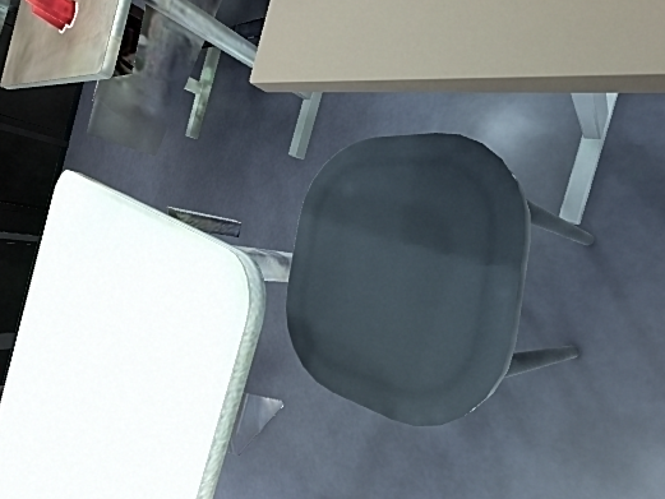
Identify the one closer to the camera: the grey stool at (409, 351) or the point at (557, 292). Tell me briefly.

That would be the grey stool at (409, 351).

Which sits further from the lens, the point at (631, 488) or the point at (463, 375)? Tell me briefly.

The point at (631, 488) is deeper.

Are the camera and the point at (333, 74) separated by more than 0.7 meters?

no

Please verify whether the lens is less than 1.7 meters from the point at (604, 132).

yes

